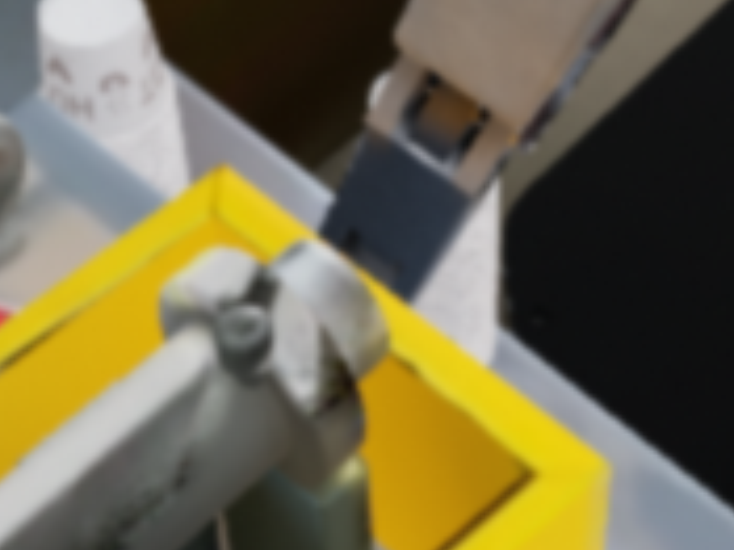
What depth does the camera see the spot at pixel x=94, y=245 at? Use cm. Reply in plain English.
58.2cm from the camera.
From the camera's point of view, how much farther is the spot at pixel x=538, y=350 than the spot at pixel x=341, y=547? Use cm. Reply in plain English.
I'd say 86.4cm.
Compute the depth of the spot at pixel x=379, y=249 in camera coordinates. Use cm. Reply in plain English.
About 64.0cm from the camera.
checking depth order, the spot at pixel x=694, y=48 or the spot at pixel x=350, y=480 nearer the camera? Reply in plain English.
the spot at pixel x=350, y=480
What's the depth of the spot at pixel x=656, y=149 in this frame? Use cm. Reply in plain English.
138.9cm.
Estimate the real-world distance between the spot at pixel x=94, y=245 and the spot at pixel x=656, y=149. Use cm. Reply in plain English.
I'd say 85.1cm.
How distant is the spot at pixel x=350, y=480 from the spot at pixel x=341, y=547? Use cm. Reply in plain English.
Straight line: 2.0cm.
